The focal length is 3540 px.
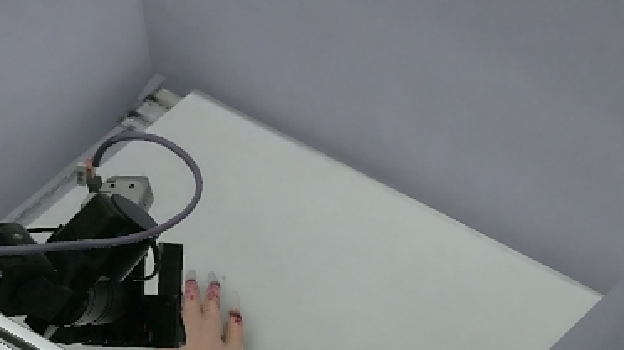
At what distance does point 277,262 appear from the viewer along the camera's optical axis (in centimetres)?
364.7

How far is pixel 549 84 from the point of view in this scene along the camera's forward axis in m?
3.446

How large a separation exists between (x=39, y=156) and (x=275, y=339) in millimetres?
398

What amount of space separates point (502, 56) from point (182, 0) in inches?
18.06

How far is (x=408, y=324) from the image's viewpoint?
140.30 inches

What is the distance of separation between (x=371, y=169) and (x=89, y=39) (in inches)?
13.29

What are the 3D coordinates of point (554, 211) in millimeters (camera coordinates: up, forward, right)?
(-37, 3560, 244)

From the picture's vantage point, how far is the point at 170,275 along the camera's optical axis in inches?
130.20

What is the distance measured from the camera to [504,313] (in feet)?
11.691

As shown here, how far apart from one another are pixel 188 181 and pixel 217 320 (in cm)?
25.5

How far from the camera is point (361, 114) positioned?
3685 mm

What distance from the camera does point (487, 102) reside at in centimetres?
352.9

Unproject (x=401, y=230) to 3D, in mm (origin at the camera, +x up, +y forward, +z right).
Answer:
(-57, 3667, 93)

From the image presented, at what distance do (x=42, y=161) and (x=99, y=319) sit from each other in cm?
59.0

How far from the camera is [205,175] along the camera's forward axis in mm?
3755

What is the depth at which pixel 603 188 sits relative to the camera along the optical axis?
3484 millimetres

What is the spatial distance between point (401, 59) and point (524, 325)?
29.7 centimetres

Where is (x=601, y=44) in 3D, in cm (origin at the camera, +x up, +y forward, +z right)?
(12.4, 335.7, 27.5)
